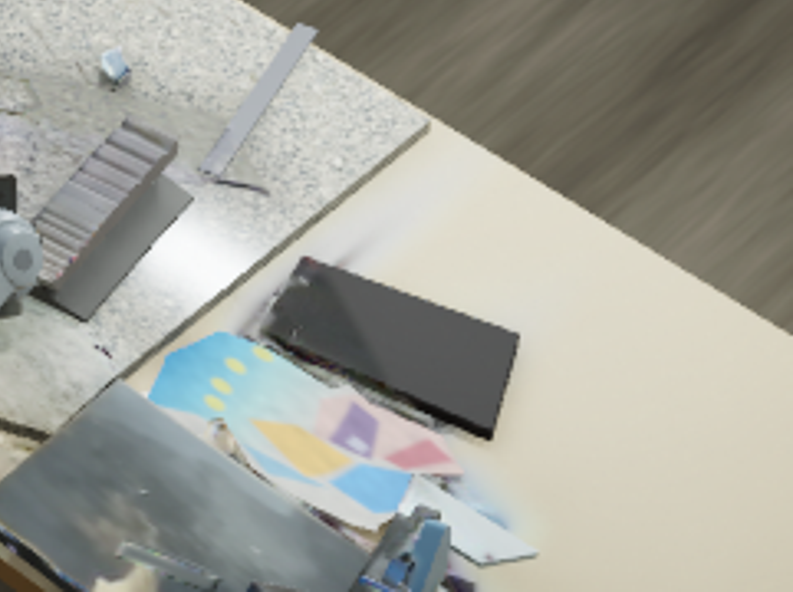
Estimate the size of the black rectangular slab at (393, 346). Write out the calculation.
Actual span ≈ 26.6 cm
Opposite edges: (273, 303), (506, 387)
Span in pixels = √((506 - 273)² + (387 - 303)²) = 248 px
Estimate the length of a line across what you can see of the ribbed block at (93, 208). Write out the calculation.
Actual span ≈ 11.7 cm
Opposite edges: (66, 184), (144, 252)
Span in pixels = √((144 - 66)² + (252 - 184)²) = 103 px
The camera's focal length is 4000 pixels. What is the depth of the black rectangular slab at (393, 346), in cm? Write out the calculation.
Depth = focal length × actual span / span in pixels = 4000 × 26.6 / 248 = 429.0 cm
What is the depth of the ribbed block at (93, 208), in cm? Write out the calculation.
Depth = focal length × actual span / span in pixels = 4000 × 11.7 / 103 = 454.4 cm
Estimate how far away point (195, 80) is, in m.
4.505
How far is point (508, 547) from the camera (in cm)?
396.5
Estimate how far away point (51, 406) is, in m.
4.164
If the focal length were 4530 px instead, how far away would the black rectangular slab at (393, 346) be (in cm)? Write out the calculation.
Depth = focal length × actual span / span in pixels = 4530 × 26.6 / 248 = 485.9 cm
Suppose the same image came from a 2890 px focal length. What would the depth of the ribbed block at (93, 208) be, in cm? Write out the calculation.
Depth = focal length × actual span / span in pixels = 2890 × 11.7 / 103 = 328.3 cm
